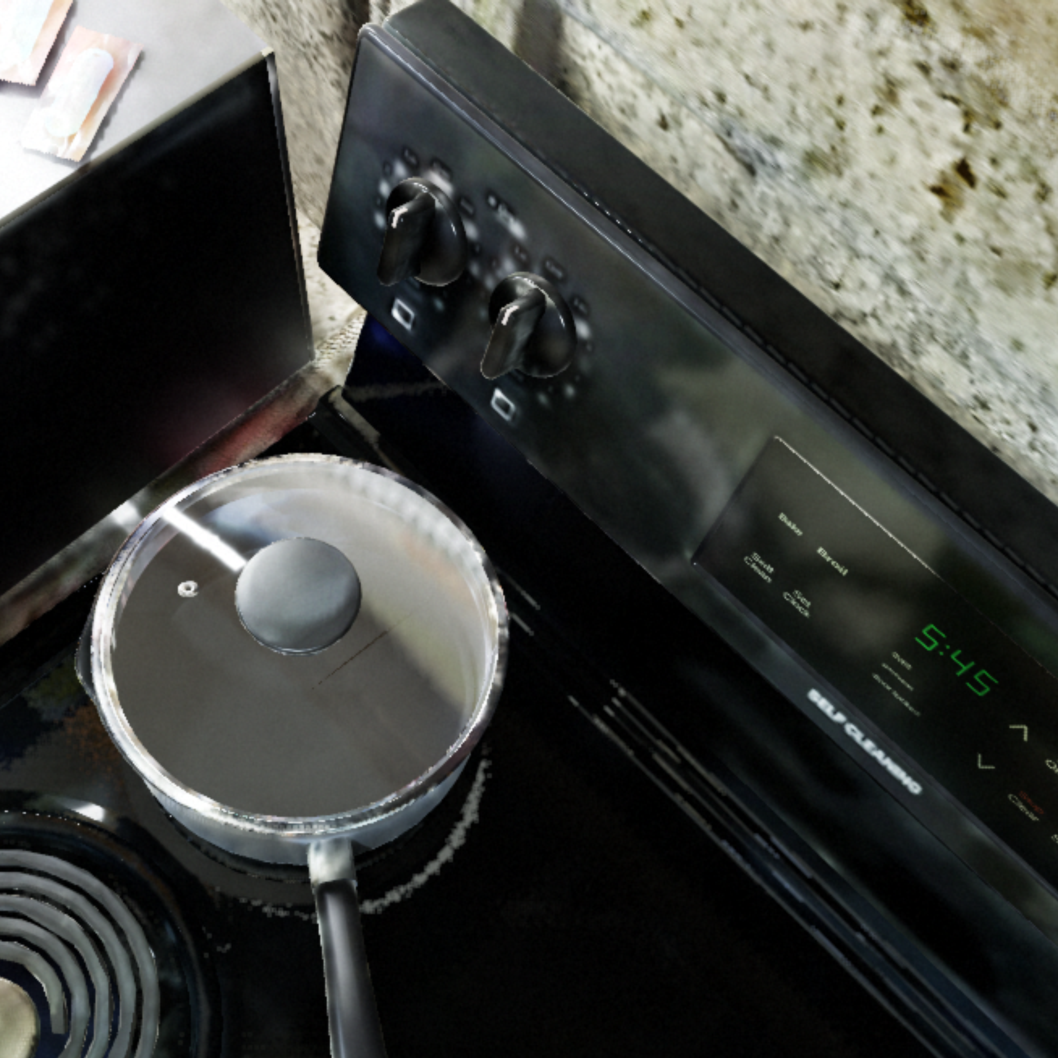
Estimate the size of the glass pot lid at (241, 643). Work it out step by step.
Actual size ≈ 20.6 cm
Edges: (90, 643), (509, 643)
Size in the image = 509 − 90 = 419 px
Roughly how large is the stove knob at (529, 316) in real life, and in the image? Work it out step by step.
Actual size ≈ 4.7 cm
Edges: (529, 273), (529, 374)
Size in the image = 374 − 273 = 101 px
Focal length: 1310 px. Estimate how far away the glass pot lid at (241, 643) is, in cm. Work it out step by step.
Distance = focal length × actual size / size in the image = 1310 × 20.6 / 419 = 64.4 cm
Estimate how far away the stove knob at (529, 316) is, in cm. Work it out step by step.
Distance = focal length × actual size / size in the image = 1310 × 4.7 / 101 = 61.0 cm
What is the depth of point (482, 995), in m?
0.696
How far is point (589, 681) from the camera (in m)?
0.759
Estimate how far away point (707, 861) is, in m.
0.735
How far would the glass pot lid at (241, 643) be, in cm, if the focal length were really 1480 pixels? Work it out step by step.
Distance = focal length × actual size / size in the image = 1480 × 20.6 / 419 = 72.8 cm
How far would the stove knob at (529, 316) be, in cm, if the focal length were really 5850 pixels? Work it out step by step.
Distance = focal length × actual size / size in the image = 5850 × 4.7 / 101 = 272.2 cm
